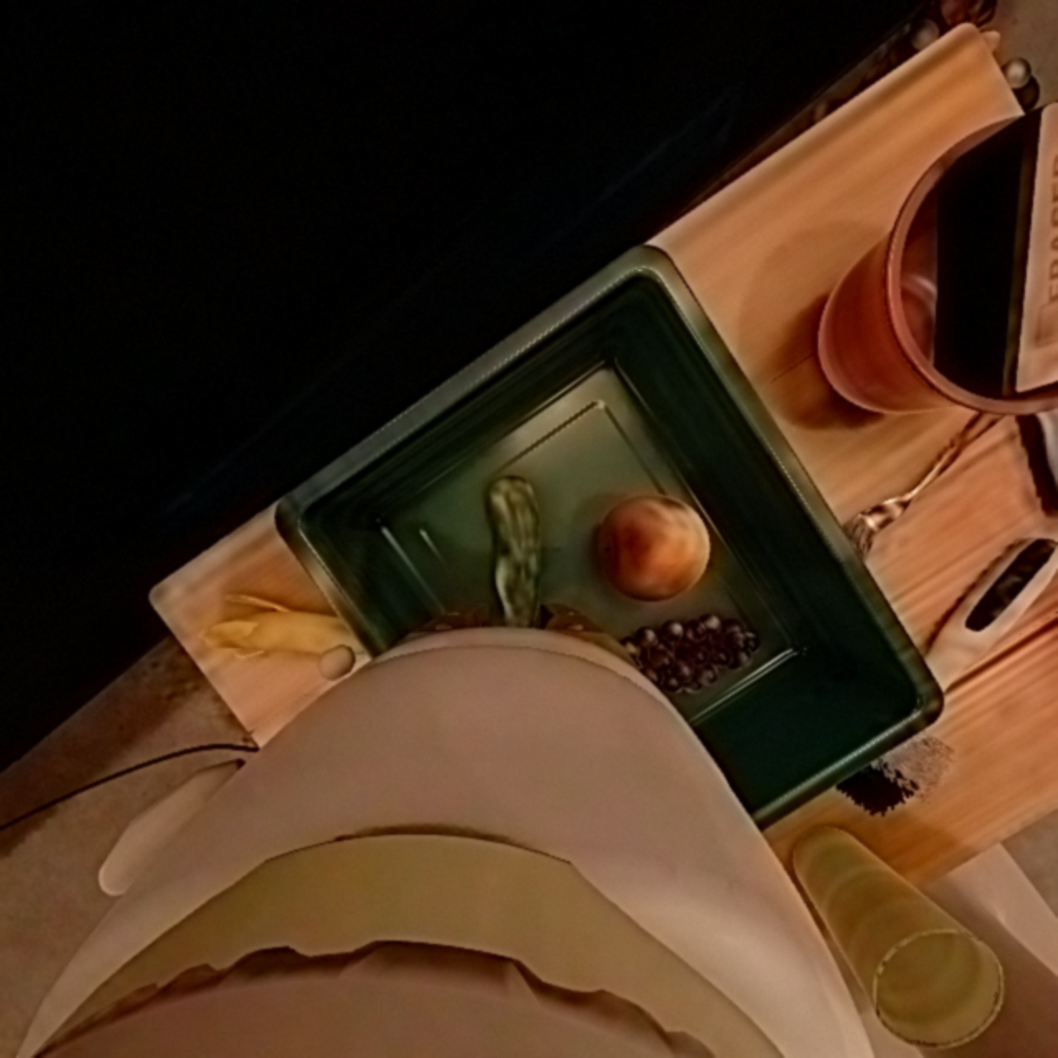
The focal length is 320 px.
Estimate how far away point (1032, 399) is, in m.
0.18
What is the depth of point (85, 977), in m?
0.03
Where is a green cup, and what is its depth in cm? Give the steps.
Location: (915, 953)
Edges: (856, 980), (924, 896)
Apparent size = √((924 - 856)² + (980 - 896)²) = 108 px
Actual size ≈ 7.3 cm
Distance from the camera = focal length × actual size / apparent size = 320 × 7.3 / 108 = 21.6 cm
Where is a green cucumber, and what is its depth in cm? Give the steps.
Location: (509, 564)
Edges: (497, 553), (540, 549)
Apparent size = √((540 - 497)² + (553 - 549)²) = 43 px
Actual size ≈ 3.1 cm
Distance from the camera = focal length × actual size / apparent size = 320 × 3.1 / 43 = 23.1 cm
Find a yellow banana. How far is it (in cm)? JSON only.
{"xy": [300, 638], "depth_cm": 23.8}
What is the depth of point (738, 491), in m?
0.22
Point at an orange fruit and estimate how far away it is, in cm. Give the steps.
Location: (635, 559)
Edges: (598, 548), (709, 548)
Apparent size = 709 - 598 = 111 px
Actual size ≈ 7.0 cm
Distance from the camera = focal length × actual size / apparent size = 320 × 7.0 / 111 = 20.2 cm
